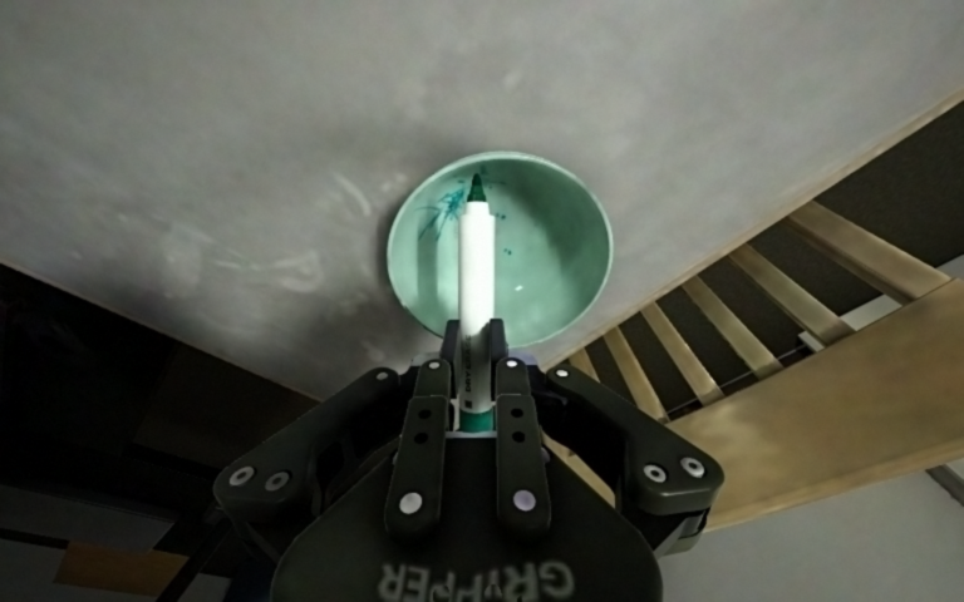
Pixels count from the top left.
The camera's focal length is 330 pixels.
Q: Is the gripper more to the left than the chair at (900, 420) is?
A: yes
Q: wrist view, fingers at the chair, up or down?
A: The answer is down.
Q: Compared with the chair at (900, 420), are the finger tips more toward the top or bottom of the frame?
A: The finger tips are nearer the top of the frame than the chair at (900, 420).
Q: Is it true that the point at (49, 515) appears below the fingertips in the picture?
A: Yes.
